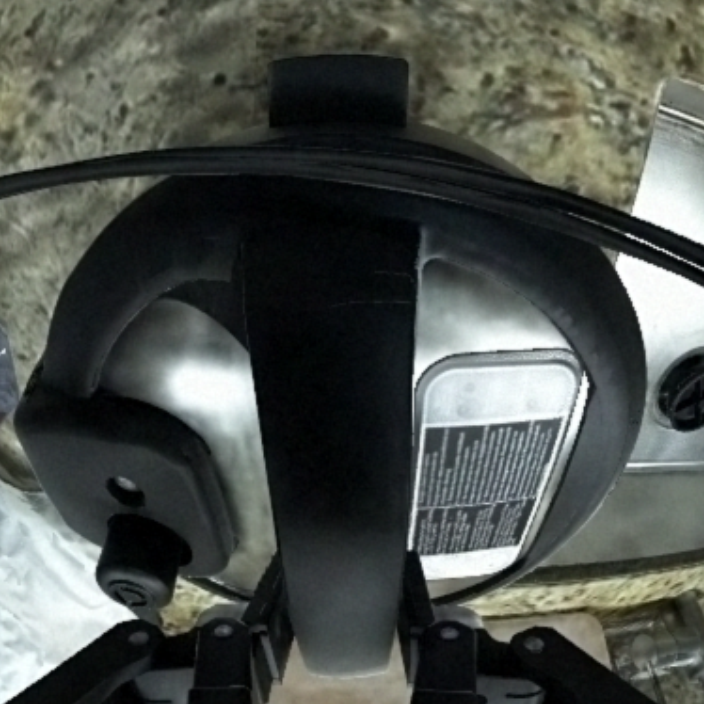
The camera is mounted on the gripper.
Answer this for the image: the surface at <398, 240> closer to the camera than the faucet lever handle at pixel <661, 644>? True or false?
True
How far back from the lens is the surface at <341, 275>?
10 centimeters
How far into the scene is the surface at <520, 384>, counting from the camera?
13 centimeters
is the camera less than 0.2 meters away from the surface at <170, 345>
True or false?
True
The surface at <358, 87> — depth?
12 centimeters
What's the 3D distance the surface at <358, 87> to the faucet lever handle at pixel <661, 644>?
52 centimeters
